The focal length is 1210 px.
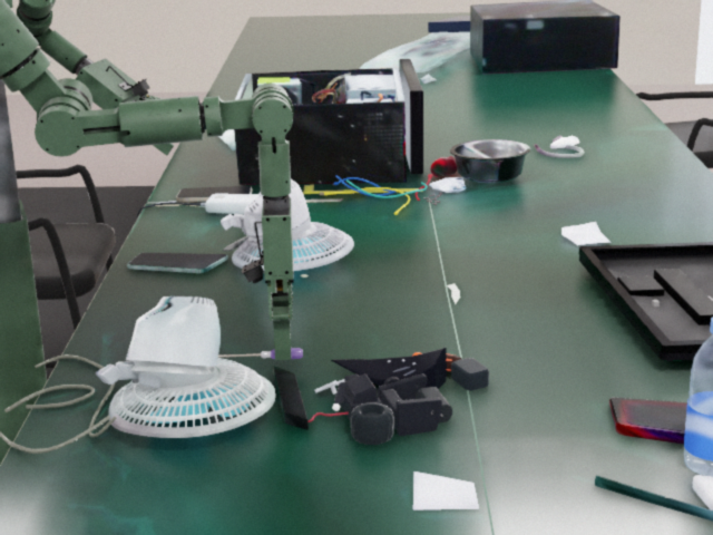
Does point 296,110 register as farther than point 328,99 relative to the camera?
No

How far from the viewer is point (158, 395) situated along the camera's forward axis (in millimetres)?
1591

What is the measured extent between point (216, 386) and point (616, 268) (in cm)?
84.0

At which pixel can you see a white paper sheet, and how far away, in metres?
[426,489], 1.459 metres

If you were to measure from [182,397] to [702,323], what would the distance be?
819 mm

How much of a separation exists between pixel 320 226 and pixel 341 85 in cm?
85.5

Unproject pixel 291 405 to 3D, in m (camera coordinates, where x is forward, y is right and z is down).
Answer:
(1.644, -0.089, 0.188)

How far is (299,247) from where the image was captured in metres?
2.140

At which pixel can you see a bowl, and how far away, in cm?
[499, 166], 263.5 cm

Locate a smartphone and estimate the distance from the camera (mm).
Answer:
(179, 263), 2201 mm

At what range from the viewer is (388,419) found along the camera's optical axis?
5.121ft

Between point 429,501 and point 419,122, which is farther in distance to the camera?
point 419,122

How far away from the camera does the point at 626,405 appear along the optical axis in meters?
1.625

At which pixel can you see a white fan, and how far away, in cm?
[172,332], 156.7 cm

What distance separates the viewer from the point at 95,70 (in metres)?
2.156

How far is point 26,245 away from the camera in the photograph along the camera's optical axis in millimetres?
2107

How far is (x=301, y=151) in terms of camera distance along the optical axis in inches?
104.87

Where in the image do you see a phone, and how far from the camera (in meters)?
(628, 417), 1.592 meters

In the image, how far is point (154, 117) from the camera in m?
1.657

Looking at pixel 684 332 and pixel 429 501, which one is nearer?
pixel 429 501

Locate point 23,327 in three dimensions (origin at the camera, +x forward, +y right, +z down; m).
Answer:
(2.151, -0.593, 0.106)

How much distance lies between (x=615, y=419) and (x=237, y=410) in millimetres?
501
